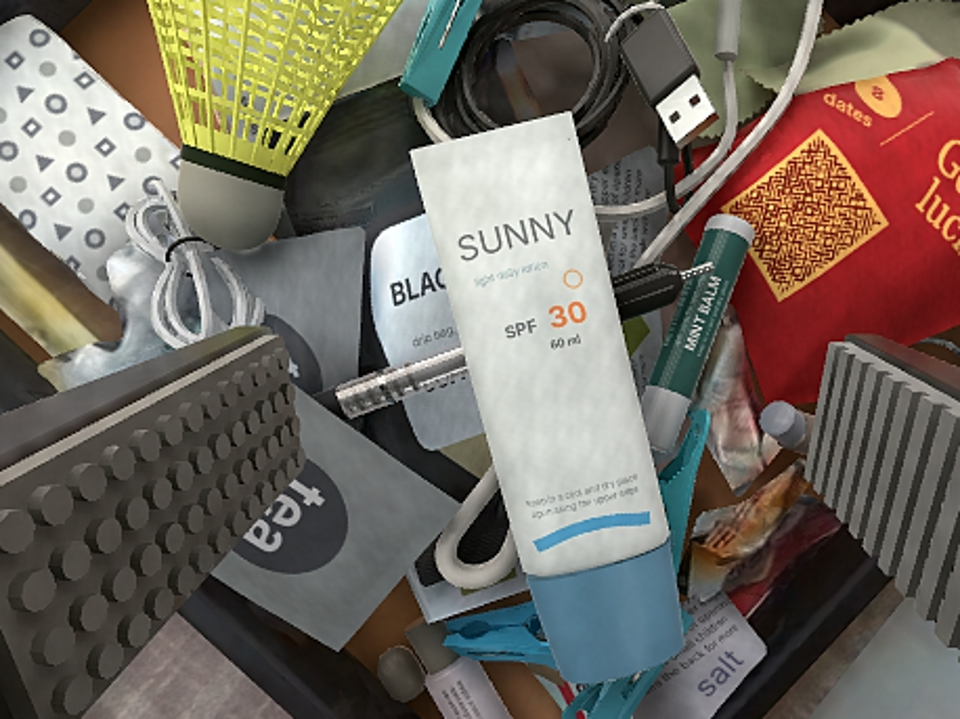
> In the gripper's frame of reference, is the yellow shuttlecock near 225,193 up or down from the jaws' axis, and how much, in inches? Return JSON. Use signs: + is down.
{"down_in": -1.1}
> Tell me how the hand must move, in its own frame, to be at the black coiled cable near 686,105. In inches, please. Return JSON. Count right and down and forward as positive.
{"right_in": 1.3, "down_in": -2.0, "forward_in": 3.1}
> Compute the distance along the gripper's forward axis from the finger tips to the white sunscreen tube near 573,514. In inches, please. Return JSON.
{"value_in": 1.4}
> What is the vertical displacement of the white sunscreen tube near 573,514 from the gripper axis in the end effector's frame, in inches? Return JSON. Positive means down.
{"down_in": 1.8}
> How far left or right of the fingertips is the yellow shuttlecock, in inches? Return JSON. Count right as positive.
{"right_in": -3.5}
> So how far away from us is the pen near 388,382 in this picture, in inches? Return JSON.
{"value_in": 6.8}
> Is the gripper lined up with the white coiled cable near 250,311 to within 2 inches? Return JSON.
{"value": false}
